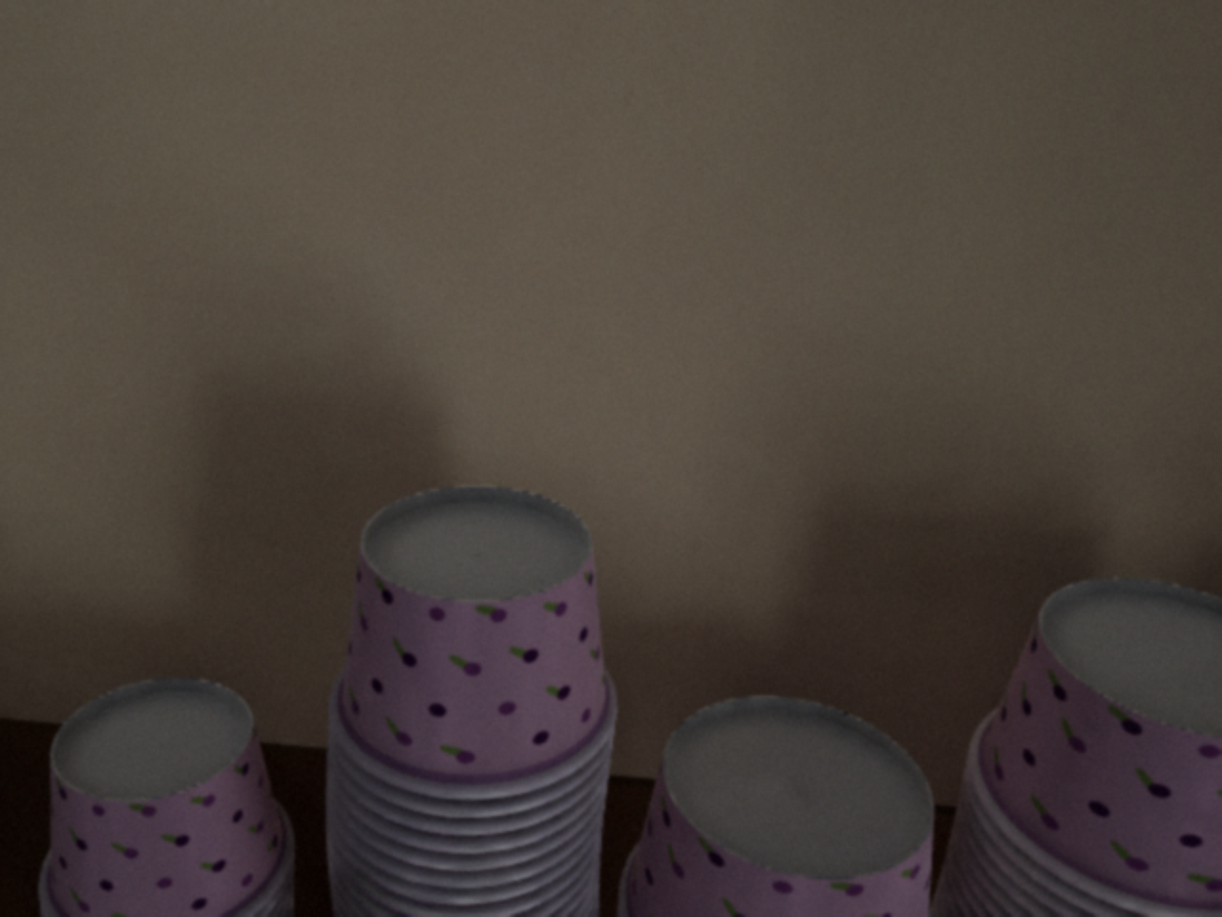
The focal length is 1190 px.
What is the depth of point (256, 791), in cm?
46.3
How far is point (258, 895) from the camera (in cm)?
46.6
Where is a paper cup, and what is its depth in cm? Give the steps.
Location: (443, 656)
Edges: (349, 629), (599, 629)
Size in the image = 599 - 349 = 250 px
True size ~ 7.8 cm
Depth = focal length * true size / size in the image = 1190 * 7.8 / 250 = 37.1 cm
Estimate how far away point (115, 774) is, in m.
0.45
